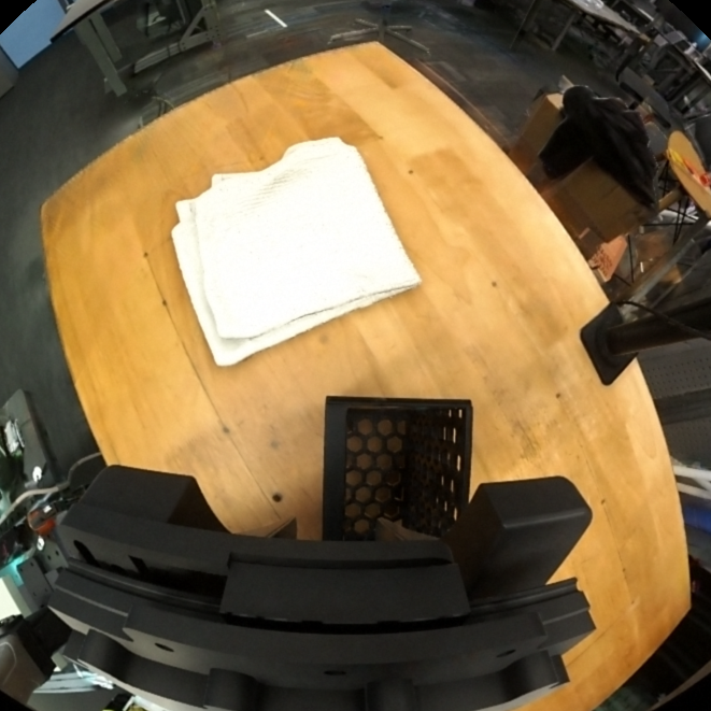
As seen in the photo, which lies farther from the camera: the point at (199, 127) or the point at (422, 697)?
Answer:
The point at (199, 127).
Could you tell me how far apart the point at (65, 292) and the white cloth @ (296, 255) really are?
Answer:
29.3 cm.
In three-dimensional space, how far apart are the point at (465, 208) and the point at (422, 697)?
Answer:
39.9 cm.
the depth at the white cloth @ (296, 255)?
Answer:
31.1 cm.
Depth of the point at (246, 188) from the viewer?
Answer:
30.9 cm.
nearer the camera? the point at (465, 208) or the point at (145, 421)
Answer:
The point at (145, 421).
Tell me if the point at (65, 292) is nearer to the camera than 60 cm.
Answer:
Yes.
